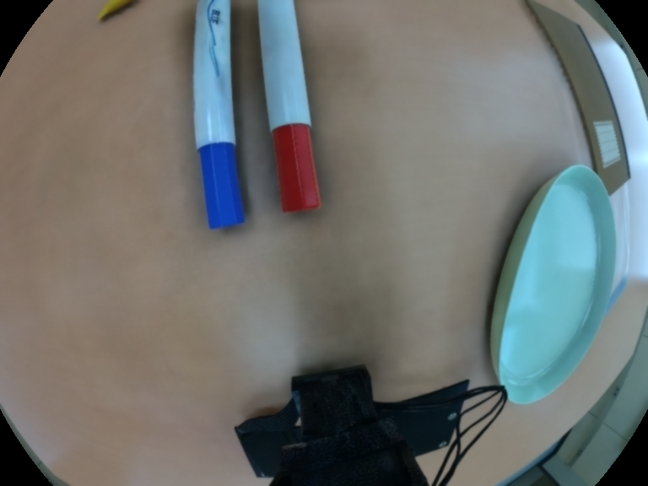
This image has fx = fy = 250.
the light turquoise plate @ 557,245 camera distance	12.5cm
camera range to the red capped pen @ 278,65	8.3cm
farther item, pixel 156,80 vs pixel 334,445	Pixel 156,80
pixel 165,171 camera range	10.0cm
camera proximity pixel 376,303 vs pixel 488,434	Pixel 376,303
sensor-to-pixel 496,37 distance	10.6cm
